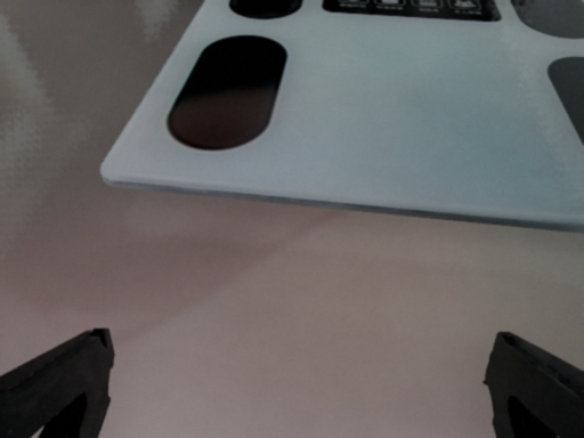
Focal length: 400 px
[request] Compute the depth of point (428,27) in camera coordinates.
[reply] 0.235 m
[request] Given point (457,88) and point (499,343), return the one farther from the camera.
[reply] point (457,88)
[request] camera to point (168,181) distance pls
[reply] 0.155 m
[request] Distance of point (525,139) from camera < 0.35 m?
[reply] yes
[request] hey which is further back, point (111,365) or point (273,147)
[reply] point (273,147)
